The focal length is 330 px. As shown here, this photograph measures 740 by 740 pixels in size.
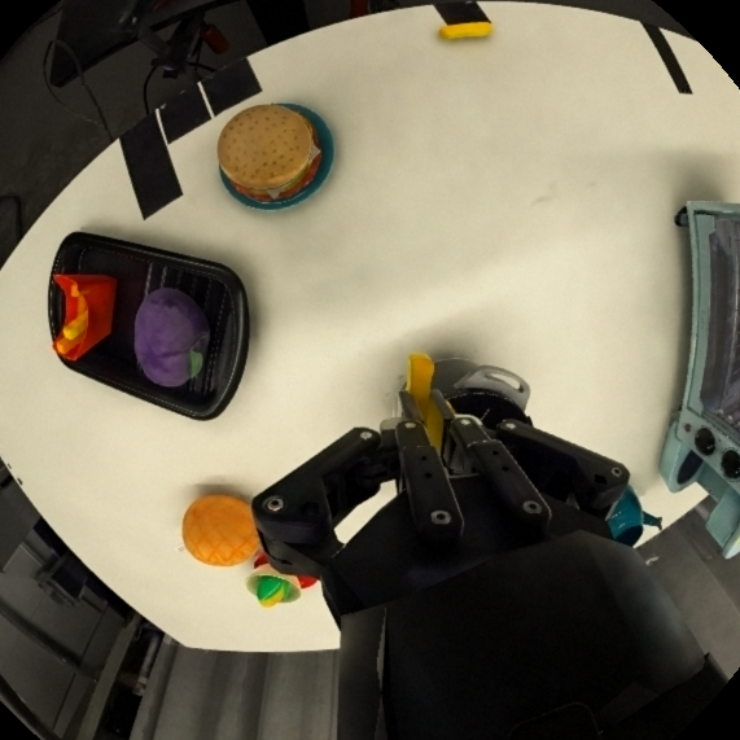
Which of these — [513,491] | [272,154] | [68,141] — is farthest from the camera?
[68,141]

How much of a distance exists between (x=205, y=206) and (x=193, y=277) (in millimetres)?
67

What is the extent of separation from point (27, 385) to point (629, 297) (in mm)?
798

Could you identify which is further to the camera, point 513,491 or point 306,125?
point 306,125

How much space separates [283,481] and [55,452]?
1.756 feet

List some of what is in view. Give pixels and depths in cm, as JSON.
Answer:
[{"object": "orange pineapple", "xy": [222, 525], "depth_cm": 30.2}, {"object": "red carton", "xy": [99, 283], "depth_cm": 22.7}, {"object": "yellow stick", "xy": [419, 366], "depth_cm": 15.9}, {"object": "toy hamburger", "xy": [271, 131], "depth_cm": 17.1}, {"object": "purple toy eggplant", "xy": [184, 340], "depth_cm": 23.5}]

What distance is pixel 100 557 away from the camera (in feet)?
1.427

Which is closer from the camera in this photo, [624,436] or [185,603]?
[624,436]

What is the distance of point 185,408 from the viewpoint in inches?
11.15

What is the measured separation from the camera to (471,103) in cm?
22.1

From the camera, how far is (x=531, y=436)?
4.63 inches

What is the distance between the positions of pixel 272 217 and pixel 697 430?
55.7 centimetres

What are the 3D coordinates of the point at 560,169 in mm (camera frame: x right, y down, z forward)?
(185, -193, 241)

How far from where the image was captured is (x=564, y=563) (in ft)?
0.128

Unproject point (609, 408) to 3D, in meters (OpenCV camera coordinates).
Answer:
(0.301, 0.046, 0.337)

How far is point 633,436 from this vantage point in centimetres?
35.7

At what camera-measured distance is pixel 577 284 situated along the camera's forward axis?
0.927 ft

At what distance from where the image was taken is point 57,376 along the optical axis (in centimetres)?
29.5
